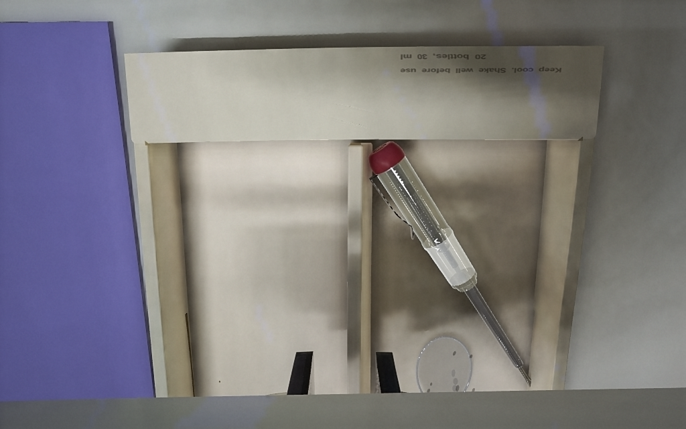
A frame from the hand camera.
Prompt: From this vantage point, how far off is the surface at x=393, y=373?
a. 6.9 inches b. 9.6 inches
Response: a. 6.9 inches

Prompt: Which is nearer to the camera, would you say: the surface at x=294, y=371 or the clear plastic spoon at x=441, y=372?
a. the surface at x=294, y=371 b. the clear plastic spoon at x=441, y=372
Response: a. the surface at x=294, y=371

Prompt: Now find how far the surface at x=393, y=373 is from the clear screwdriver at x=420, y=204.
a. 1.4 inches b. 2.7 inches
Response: b. 2.7 inches

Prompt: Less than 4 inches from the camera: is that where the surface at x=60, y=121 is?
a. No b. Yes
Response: a. No

